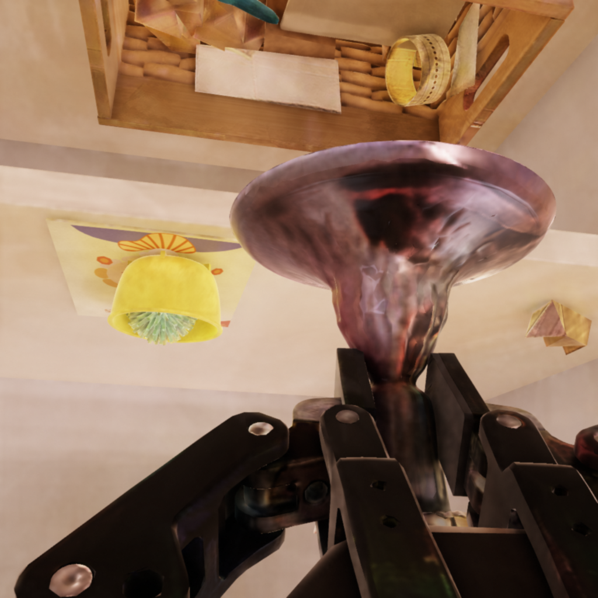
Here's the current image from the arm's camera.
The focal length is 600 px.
Between pixel (444,124) and pixel (195,289), the nearer to the camera turns out to be pixel (195,289).
The camera sees the index card at pixel (281,72) at a depth of 50.3 cm.
The yellow cup at pixel (140,292) lies at a distance from the dark purple candle holder at pixel (393,197) of about 18.5 cm.
